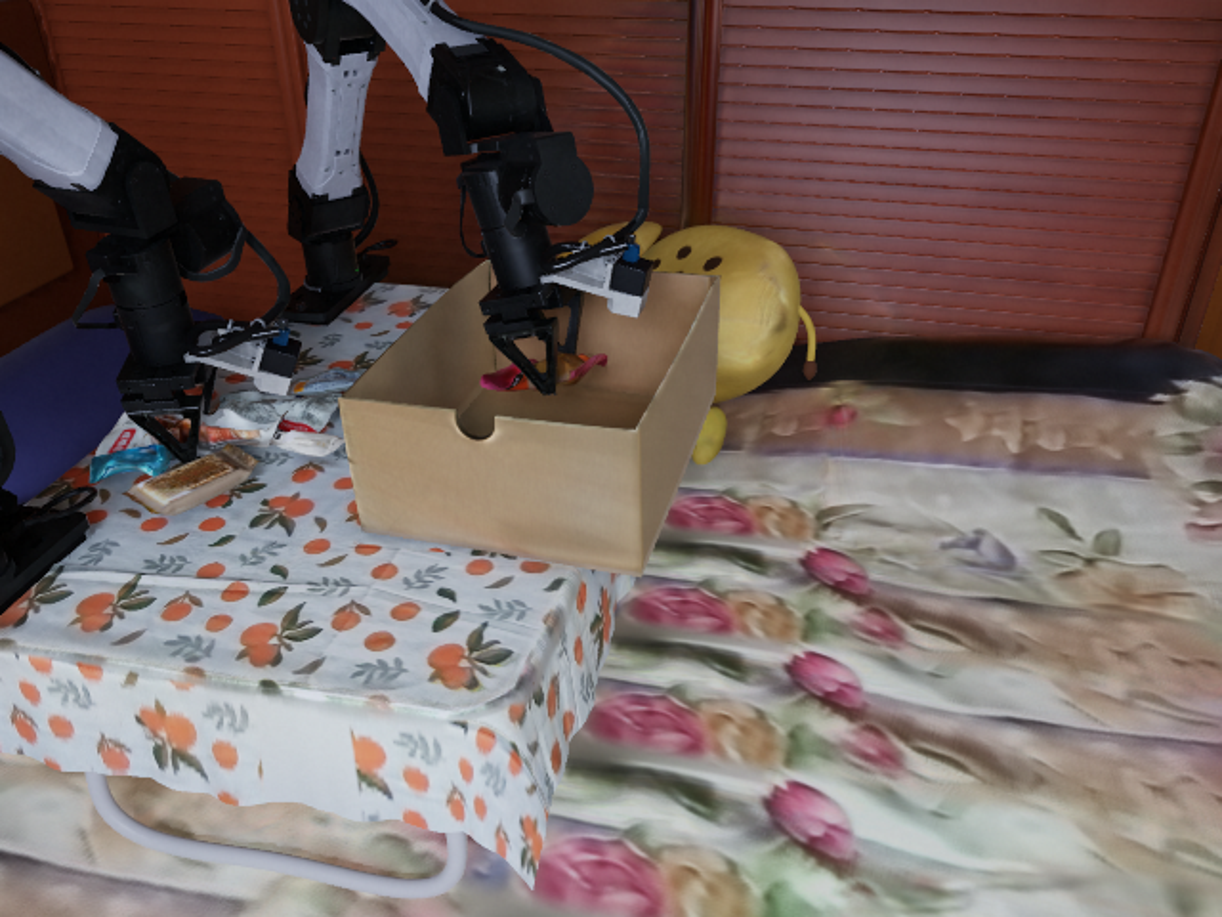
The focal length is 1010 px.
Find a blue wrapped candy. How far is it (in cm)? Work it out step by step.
Position in the image: (111, 463)
Edge pixels: (90, 466), (169, 458)
Apparent size = √((169 − 90)² + (466 − 458)²) = 79 px
Actual size ≈ 6.9 cm
Depth = focal length × actual size / apparent size = 1010 × 6.9 / 79 = 88.2 cm
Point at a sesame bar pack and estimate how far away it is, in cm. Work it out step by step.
Position in the image: (167, 490)
Edge pixels: (142, 506), (251, 458)
Apparent size = √((251 − 142)² + (506 − 458)²) = 119 px
Actual size ≈ 10.0 cm
Depth = focal length × actual size / apparent size = 1010 × 10.0 / 119 = 84.9 cm
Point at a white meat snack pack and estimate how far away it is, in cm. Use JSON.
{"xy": [214, 428], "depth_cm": 94.8}
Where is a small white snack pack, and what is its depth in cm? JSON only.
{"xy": [304, 444], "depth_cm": 93.5}
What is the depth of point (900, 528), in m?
1.28
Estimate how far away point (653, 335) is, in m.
1.00
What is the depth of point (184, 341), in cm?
87.9
